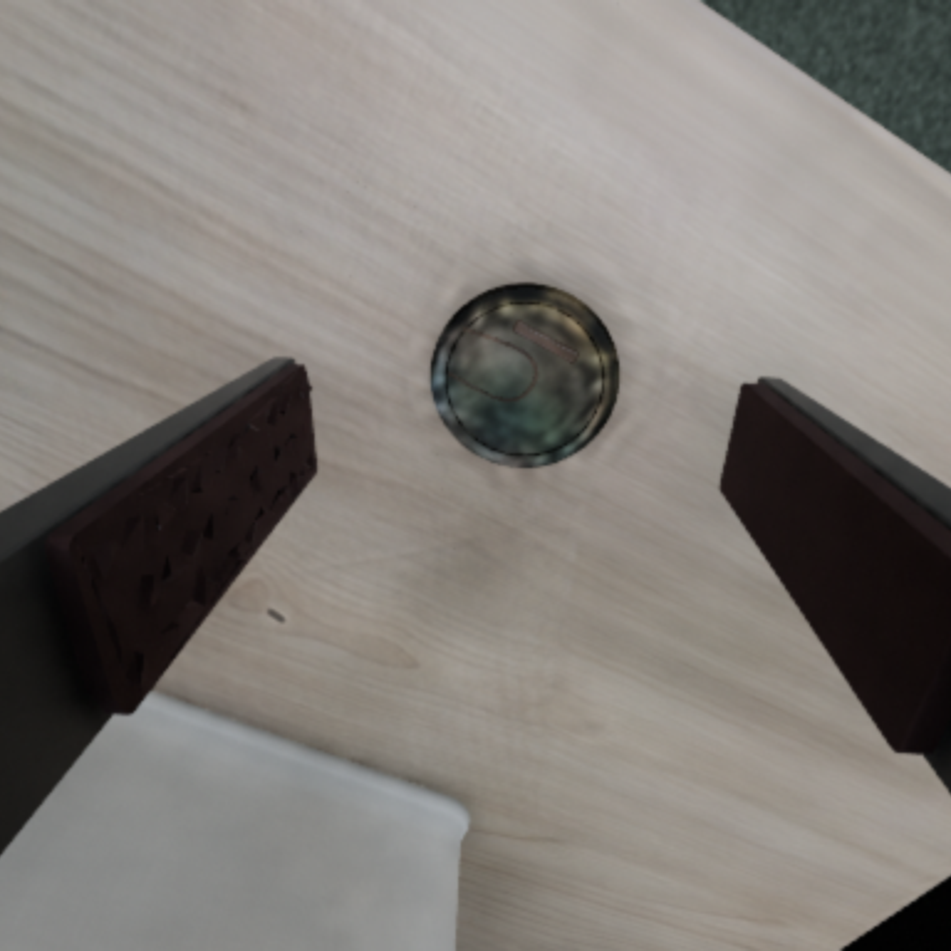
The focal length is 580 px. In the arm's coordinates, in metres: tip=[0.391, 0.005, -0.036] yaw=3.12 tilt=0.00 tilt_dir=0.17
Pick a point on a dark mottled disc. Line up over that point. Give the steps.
Dark mottled disc: at (551, 387)
Going straight down, the gripper lands at: (524, 353)
Gap right in the picture ≈ 0.007 m
Gap up in the picture ≈ -0.009 m
Picture right, in the arm's axes = (cos(yaw), sin(yaw)) = (cos(3.12), sin(3.12)) = (-1.000, 0.022)
Picture up, in the arm's axes = (-sin(yaw), cos(yaw)) = (-0.022, -1.000)
Move = gap right × picture right + gap up × picture up = 0.007 × (-1.000, 0.022) + (-0.009) × (-0.022, -1.000) = (-0.007, 0.009) m
Target = tip + move = (0.391, 0.005) + (-0.007, 0.009) = (0.384, 0.014) m
Length of the move = √((-0.007)² + 0.009²) = 0.011 m
Lined up to begin with (within 0.02 m)? 0.011 < 0.02, so yes
